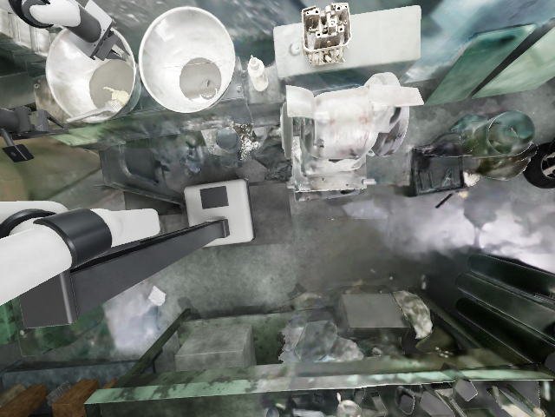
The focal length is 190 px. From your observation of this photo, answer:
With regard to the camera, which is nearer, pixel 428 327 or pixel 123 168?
pixel 123 168

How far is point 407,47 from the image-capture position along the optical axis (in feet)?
1.872

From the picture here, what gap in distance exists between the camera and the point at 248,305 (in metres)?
1.657

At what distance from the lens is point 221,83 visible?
0.680 metres

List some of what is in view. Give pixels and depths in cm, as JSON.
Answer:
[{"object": "grinding wheel machine", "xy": [377, 126], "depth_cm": 38.4}, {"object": "deep round basin", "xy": [186, 88], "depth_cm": 68.8}, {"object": "yellow bristled brush", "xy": [111, 108], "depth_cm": 67.0}]

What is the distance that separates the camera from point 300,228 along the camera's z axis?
159.5 centimetres

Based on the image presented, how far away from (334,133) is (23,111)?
0.823 m

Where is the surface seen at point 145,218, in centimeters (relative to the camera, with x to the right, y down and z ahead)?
(-42.2, 3.2, 61.4)

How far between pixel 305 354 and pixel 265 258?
0.712 metres

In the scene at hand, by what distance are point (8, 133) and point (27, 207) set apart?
39.1cm

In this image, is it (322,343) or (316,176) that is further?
(322,343)

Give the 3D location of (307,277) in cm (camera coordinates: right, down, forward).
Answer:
(25.1, 57.8, 161.4)

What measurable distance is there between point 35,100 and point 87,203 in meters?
1.244

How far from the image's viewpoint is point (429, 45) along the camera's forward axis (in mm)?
1104

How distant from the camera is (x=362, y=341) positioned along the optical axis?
127.9 cm

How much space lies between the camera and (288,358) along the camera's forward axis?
1.441m

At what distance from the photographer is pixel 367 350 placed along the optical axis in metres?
1.223

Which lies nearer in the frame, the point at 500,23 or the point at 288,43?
the point at 288,43
